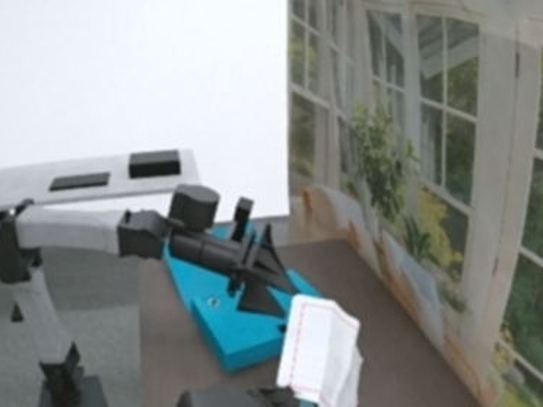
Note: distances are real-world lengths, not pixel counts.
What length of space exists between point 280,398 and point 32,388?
5.688 ft

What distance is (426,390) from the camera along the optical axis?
0.90m

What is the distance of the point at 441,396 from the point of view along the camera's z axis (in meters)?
0.88

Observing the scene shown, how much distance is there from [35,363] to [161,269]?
111.0 cm

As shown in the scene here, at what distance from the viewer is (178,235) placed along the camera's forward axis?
0.67 meters

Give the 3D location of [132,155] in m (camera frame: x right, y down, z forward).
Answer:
(-0.713, -0.254, 2.186)

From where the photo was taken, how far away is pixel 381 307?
119.3 centimetres

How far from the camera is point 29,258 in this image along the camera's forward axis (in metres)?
0.69

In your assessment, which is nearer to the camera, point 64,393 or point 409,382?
point 64,393

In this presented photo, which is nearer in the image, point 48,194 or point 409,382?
point 409,382

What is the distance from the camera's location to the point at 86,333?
2.09m

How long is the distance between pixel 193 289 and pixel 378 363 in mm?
553

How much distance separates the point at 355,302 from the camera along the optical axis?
1.21 m

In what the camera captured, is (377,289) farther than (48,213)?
Yes

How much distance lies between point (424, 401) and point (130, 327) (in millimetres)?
1690

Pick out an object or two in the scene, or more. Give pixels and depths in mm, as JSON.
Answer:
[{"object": "white document sheet", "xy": [327, 347], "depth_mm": 608}]

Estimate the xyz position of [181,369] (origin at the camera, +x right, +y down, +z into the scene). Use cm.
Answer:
(-20.9, 38.0, 95.1)

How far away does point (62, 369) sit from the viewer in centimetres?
75.8
